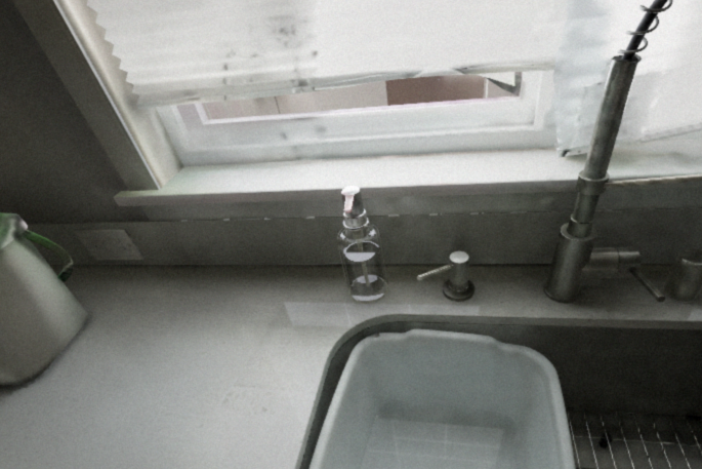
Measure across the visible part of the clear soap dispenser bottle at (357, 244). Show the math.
Real size ~ 6.7 cm
Endpoints: (338, 248), (382, 240)
Apparent size = sqrt((382 - 338)**2 + (248 - 240)**2) = 45 px
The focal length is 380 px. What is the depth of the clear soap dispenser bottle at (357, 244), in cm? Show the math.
Distance = focal length * real size / apparent size = 380 * 6.7 / 45 = 56.6 cm
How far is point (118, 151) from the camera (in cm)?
62.6
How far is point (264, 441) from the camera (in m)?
0.479
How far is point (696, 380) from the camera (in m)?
0.605
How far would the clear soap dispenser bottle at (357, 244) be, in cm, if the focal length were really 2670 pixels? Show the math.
Distance = focal length * real size / apparent size = 2670 * 6.7 / 45 = 397.5 cm
